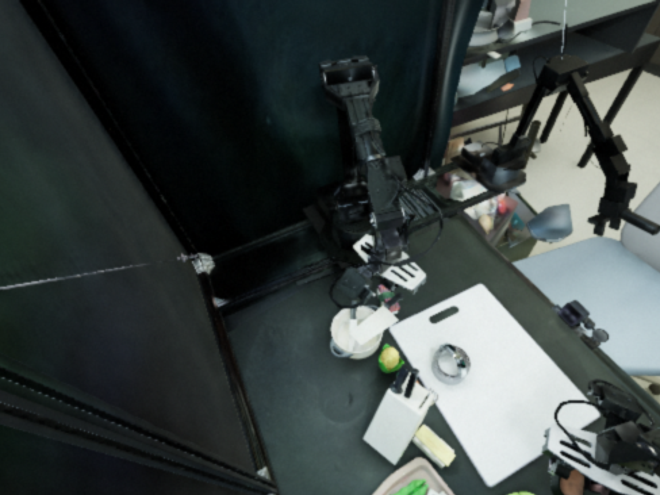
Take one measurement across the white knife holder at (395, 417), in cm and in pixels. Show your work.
Actual size ≈ 7.4 cm
Edge pixels: (378, 407), (416, 430)
Size in pixels = √((416 - 378)² + (430 - 407)²) = 44 px
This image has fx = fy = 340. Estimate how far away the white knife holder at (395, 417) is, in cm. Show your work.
Distance from the camera = focal length · actual size / size in pixels = 340 · 7.4 / 44 = 57.2 cm
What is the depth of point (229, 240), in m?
0.977
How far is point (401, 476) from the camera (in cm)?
62.2
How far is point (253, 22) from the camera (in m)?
0.629
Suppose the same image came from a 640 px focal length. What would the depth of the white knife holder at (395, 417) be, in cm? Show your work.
Distance from the camera = focal length · actual size / size in pixels = 640 · 7.4 / 44 = 107.6 cm
